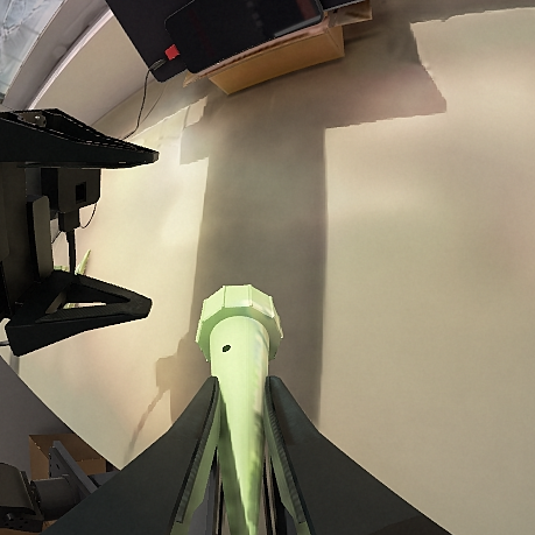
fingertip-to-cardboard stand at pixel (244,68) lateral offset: 0.003 meters right.
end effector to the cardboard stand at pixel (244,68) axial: 0.291 meters.
